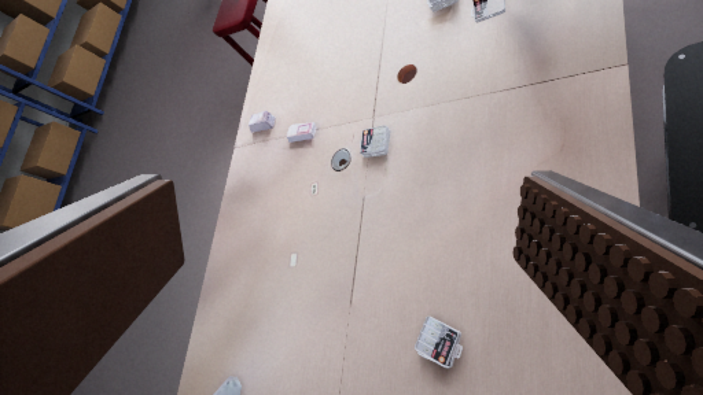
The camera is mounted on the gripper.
the hook box near (371, 140)–the small white box near (294, 133) distance: 263 mm
the point at (140, 210)–the point at (168, 205) distance: 11 mm
the point at (32, 347)–the point at (654, 17) distance: 1866 mm
the point at (617, 259)–the point at (633, 110) distance: 1618 mm
distance from camera to the small white box near (294, 133): 1115 mm
